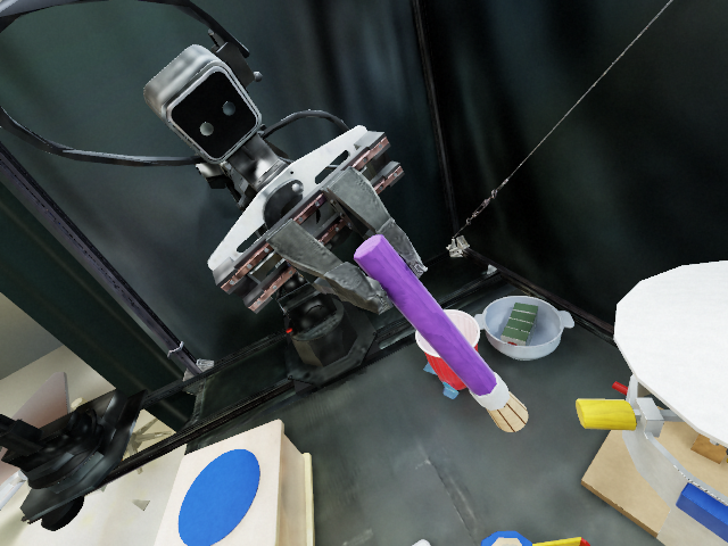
If I drew a straight line from the brush at (451,345) to the blue disc at (232,476), how long would it be? Answer in mm. Answer in a sentence.
From the brush at (451,345) to the blue disc at (232,476) it is 376 mm.

I want to know how far the round bowl at (553,332) is from the camera. Answer in mm. Answer in a sentence.
In camera coordinates, the round bowl at (553,332) has a depth of 510 mm.

Say how far the round bowl at (553,332) is from the wooden box at (292,526). Answer in mm. Answer in a sentence.
The round bowl at (553,332) and the wooden box at (292,526) sit about 485 mm from each other.

Camera-to-point (156,192) range? Answer in mm. Answer in a sentence.
Relative to the camera, point (156,192) sits at a depth of 553 mm.

Let me know whether the blue disc at (232,476) is farther from the camera than 300 mm. (yes/no)
Yes

